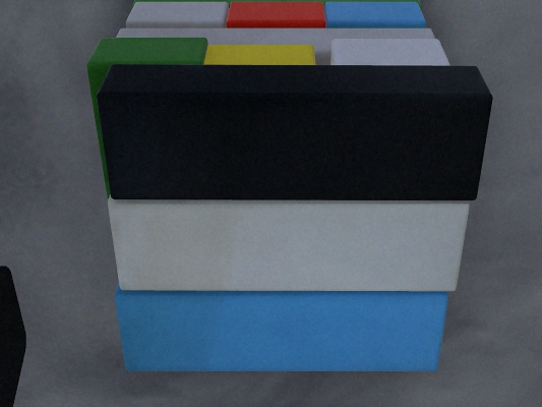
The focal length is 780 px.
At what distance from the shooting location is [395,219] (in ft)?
0.362

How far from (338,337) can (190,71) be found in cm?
4.8

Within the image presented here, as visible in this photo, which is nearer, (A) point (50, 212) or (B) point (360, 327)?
(B) point (360, 327)

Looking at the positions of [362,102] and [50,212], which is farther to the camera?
[50,212]

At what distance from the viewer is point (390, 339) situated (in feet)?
0.403

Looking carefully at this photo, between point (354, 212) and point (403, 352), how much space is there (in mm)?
29

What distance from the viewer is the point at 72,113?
0.160 m

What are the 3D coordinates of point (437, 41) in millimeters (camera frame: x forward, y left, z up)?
(115, -25, 24)

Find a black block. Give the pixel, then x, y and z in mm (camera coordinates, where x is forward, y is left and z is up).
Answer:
(205,126), at (102, 9, 10)

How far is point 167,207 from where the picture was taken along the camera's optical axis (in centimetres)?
11.0

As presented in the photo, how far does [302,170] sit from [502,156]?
7.4 cm

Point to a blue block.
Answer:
(402, 16)

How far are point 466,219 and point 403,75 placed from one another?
23mm

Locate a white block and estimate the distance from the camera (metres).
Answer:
(392, 240), 0.112 metres

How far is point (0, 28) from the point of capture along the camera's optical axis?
15.1 centimetres

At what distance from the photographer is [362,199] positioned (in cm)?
10.8

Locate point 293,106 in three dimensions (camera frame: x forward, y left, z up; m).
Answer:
(0.100, -0.003, 0.013)

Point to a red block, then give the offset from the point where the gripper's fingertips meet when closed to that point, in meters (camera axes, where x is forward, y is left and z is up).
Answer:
(240,10), offset (0.023, 0.010, 0.046)

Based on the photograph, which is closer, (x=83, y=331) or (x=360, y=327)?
(x=360, y=327)

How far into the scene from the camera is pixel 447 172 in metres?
0.105

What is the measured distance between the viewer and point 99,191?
170mm
